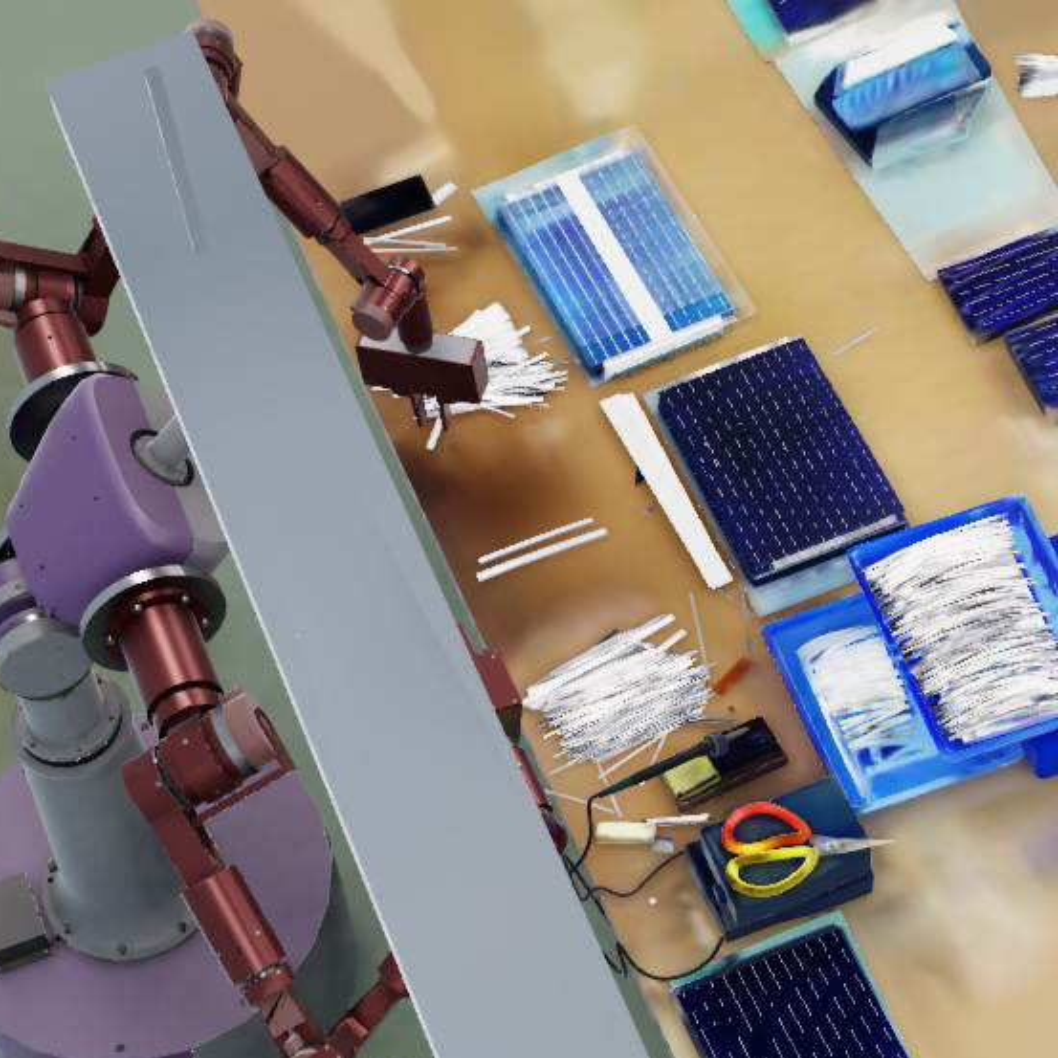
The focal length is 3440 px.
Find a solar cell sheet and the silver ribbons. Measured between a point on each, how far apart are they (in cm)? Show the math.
Solar cell sheet: at (747, 389), depth ≈ 454.0 cm
Silver ribbons: at (1001, 668), depth ≈ 417.1 cm
Difference in the image plane ≈ 45.6 cm
Depth difference = 454.0 - 417.1 = 36.9 cm
Distance = sqrt(difference in the image plane^2 + depth difference^2) = sqrt(45.6^2 + 36.9^2) = 58.7 cm
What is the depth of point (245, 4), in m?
5.089
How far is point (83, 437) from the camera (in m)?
4.063
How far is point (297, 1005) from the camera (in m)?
3.910
